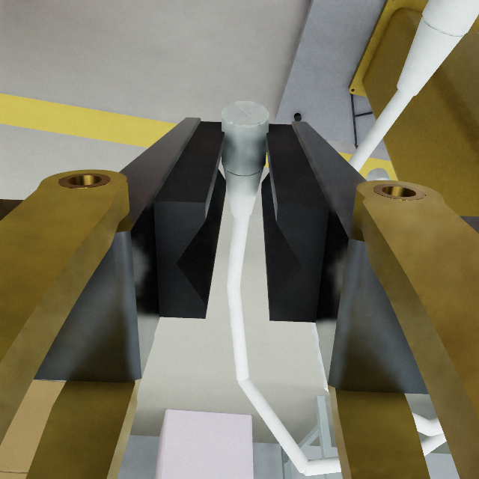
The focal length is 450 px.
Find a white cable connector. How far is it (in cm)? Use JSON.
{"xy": [237, 122], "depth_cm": 10.8}
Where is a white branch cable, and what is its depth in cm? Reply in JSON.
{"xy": [400, 97], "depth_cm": 12.7}
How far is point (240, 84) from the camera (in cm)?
94.8
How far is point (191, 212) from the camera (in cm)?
6.5
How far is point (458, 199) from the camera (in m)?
0.542
